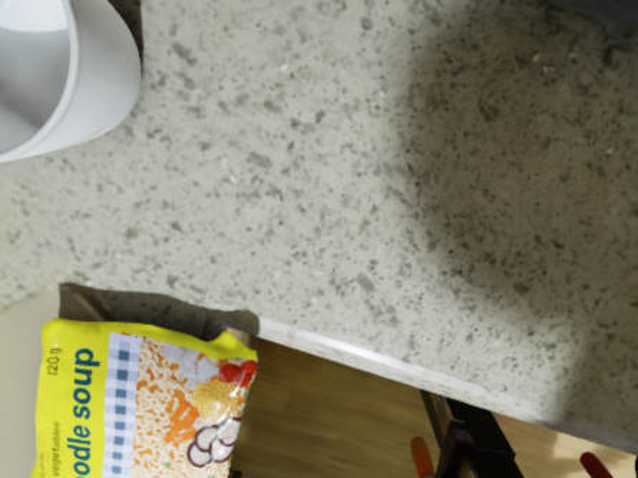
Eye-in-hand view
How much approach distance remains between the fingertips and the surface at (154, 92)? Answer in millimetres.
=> 246
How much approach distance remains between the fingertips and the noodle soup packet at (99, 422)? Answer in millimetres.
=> 218
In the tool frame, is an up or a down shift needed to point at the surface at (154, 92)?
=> up
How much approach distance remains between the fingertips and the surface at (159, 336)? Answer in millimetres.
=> 228
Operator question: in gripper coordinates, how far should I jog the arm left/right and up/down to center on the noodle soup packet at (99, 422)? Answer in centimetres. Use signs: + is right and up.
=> [-17.0, -12.1]
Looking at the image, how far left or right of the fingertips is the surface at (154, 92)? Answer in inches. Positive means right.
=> -5.0
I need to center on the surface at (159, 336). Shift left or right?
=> left
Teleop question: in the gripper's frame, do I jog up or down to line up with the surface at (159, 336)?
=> down
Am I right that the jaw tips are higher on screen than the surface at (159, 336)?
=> no
